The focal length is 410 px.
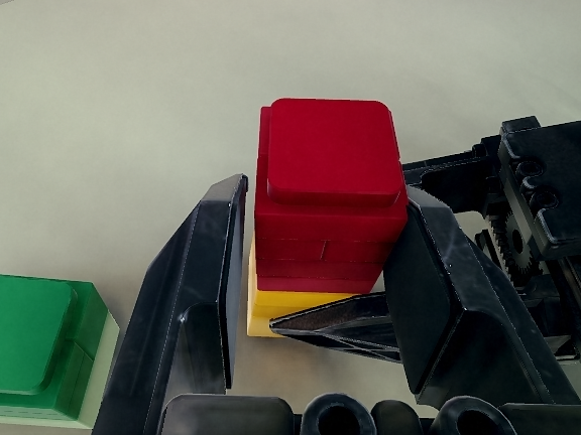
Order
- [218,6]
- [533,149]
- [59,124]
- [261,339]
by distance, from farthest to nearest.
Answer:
1. [218,6]
2. [59,124]
3. [261,339]
4. [533,149]

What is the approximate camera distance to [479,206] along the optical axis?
149 millimetres

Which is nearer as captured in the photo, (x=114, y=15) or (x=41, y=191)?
(x=41, y=191)

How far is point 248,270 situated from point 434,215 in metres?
0.095

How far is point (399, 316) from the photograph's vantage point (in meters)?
0.086

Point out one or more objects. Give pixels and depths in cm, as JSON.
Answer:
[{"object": "red cube", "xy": [342, 242], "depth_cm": 9.0}]

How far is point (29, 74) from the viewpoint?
200 mm

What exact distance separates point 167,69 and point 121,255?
114 mm

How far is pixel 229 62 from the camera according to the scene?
0.229 m

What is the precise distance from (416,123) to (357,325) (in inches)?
5.64

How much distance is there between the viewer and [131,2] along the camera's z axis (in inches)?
9.74

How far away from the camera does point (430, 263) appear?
0.071 meters

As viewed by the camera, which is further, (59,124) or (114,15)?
(114,15)

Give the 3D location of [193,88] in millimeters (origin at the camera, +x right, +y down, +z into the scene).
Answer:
(-52, -69, 213)

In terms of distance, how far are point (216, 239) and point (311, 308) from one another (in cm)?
6.2

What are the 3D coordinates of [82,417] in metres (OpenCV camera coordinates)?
(-0.058, 0.055, 0.109)

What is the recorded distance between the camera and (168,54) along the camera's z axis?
0.225 m

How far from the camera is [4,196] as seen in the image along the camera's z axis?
160 millimetres
